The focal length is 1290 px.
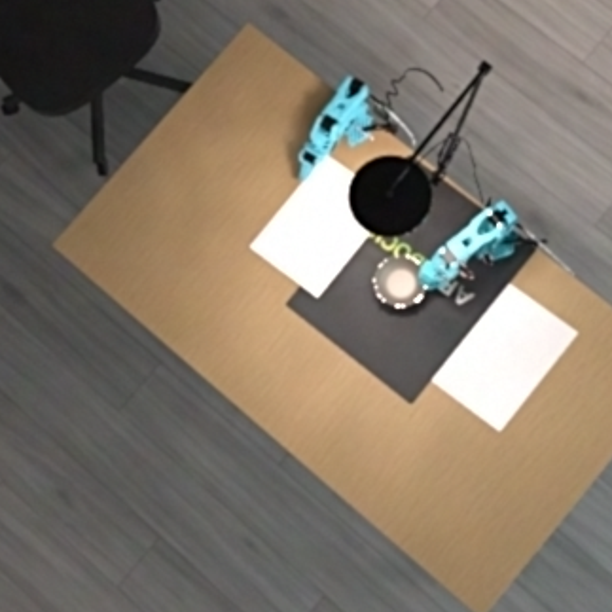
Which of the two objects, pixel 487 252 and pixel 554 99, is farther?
pixel 554 99

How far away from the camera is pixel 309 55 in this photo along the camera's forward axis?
13.076ft

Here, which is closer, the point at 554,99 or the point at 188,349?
the point at 188,349

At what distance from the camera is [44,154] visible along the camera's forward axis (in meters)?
4.02

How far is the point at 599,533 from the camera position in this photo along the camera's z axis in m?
3.67

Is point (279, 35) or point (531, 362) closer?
point (531, 362)

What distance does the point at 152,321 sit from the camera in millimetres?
3139

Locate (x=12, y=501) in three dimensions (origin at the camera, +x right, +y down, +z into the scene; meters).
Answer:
(-0.871, 0.577, 3.852)

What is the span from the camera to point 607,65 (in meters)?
3.89

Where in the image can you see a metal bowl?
(389,277)

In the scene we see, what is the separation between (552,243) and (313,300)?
1.02 m

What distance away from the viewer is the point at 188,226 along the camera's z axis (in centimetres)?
316.9

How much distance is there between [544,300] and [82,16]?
59.90 inches

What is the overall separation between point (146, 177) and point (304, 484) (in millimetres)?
1090

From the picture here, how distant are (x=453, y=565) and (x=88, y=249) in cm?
116.1

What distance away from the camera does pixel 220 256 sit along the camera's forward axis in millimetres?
3149

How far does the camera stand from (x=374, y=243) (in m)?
3.12

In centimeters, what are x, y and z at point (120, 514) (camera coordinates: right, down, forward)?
(-54.5, 61.0, 381.4)
